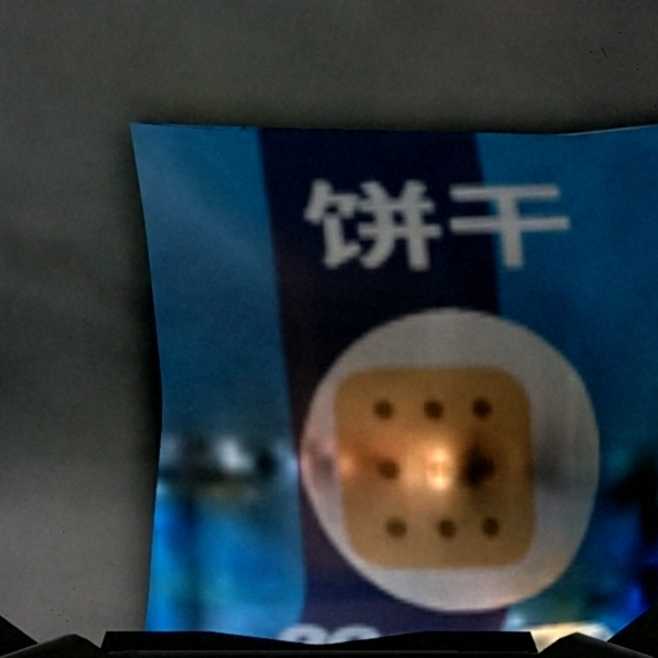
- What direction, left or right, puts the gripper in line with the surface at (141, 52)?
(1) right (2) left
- 2
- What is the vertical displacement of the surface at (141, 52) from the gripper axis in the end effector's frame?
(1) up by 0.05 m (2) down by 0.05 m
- 1
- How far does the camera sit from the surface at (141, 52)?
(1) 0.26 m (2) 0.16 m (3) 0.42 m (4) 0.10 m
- 2
